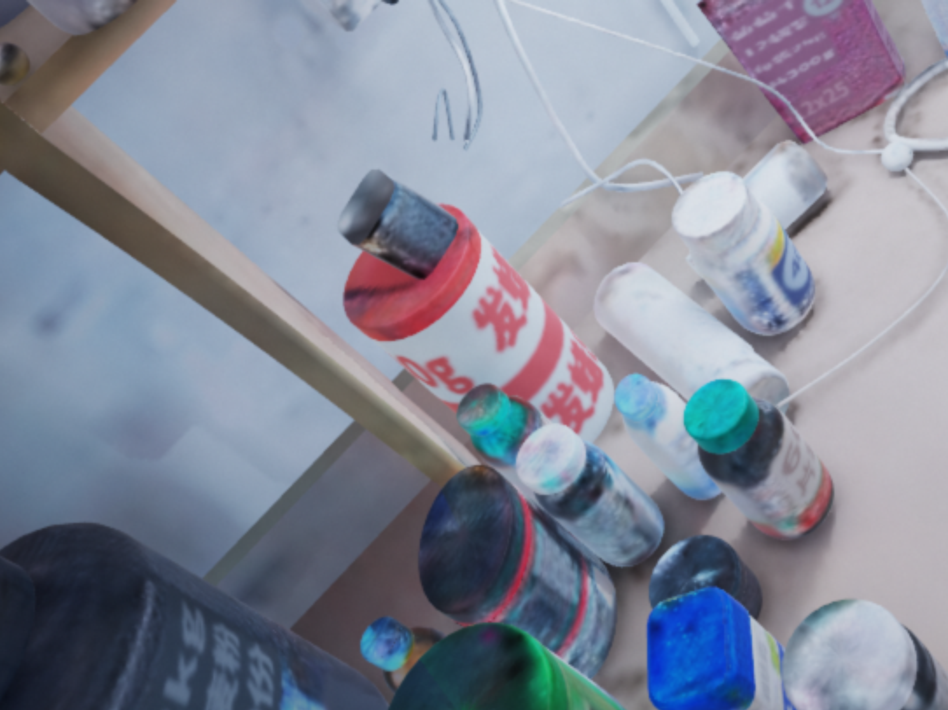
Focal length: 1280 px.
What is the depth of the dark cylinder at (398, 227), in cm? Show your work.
Physical size ≈ 6.4 cm
Edge pixels: (349, 197), (443, 254)
Size in the image = √((443 - 349)² + (254 - 197)²) = 110 px
Depth = focal length × physical size / size in the image = 1280 × 6.4 / 110 = 74.5 cm
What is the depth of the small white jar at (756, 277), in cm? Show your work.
Physical size ≈ 5.8 cm
Edge pixels: (722, 302), (797, 248)
Size in the image = √((797 - 722)² + (302 - 248)²) = 92 px
Depth = focal length × physical size / size in the image = 1280 × 5.8 / 92 = 80.7 cm
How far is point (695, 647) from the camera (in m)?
0.633
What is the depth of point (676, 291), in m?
0.855
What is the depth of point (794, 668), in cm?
57.5
